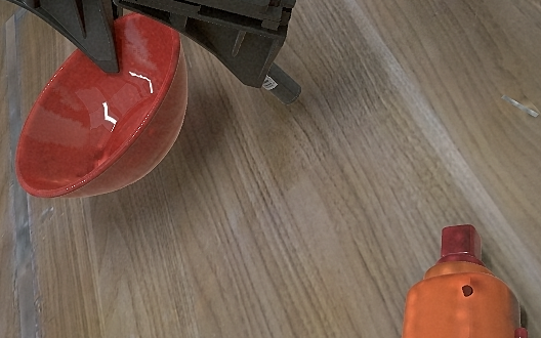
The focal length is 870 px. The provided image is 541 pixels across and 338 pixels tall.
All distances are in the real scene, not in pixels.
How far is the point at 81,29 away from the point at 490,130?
32.7cm

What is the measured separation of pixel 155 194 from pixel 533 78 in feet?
1.015

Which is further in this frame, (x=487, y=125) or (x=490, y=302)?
(x=487, y=125)

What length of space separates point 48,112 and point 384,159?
11.15 inches

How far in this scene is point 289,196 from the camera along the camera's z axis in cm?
57.6

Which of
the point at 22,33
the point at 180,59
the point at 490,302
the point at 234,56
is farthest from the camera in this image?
the point at 22,33

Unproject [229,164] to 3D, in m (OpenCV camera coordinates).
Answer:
(-0.031, -0.003, 0.638)

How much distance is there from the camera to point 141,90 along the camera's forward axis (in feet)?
2.223

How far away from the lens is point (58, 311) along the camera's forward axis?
2.227 ft

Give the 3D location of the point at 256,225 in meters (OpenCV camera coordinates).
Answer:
(-0.009, 0.038, 0.582)

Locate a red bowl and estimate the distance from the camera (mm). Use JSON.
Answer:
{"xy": [136, 110], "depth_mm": 677}

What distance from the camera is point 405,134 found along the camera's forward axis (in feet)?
1.765

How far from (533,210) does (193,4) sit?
21.2cm

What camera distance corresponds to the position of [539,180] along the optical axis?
0.457 meters

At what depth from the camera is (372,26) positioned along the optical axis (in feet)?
2.022

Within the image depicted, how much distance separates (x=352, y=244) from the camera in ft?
1.697

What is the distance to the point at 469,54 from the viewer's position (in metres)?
0.539
